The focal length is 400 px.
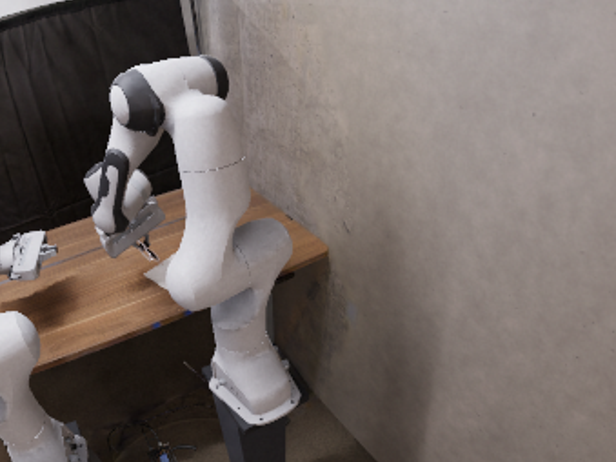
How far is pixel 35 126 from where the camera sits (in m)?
1.220

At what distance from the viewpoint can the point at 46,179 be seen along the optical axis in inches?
52.21

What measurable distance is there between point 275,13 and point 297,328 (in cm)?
129.5

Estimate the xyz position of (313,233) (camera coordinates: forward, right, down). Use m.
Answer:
(1.433, 0.019, 0.010)

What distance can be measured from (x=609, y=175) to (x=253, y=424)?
33.16 inches

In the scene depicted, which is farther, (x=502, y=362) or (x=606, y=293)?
(x=502, y=362)

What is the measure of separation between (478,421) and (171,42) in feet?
5.674

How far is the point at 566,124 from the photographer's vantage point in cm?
61.3

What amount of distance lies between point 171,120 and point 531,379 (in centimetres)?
94.4

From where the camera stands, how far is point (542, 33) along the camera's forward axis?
0.583 metres

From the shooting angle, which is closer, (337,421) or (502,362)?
(502,362)

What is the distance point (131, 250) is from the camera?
4.356 feet

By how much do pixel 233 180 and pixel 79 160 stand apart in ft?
3.680

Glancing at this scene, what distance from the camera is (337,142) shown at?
116.9cm

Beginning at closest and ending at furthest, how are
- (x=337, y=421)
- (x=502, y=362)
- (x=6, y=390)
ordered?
1. (x=6, y=390)
2. (x=502, y=362)
3. (x=337, y=421)

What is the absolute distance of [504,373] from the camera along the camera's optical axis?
89.1cm

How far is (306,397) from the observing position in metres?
0.855

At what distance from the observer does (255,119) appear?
1514 millimetres

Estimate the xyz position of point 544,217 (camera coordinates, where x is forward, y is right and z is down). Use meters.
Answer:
(0.710, 0.472, -0.023)

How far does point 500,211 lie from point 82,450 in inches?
40.13

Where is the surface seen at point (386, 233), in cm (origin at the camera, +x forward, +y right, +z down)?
(112.0, 22.0, 0.8)

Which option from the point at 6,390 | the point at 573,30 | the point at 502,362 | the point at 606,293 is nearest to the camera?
the point at 6,390
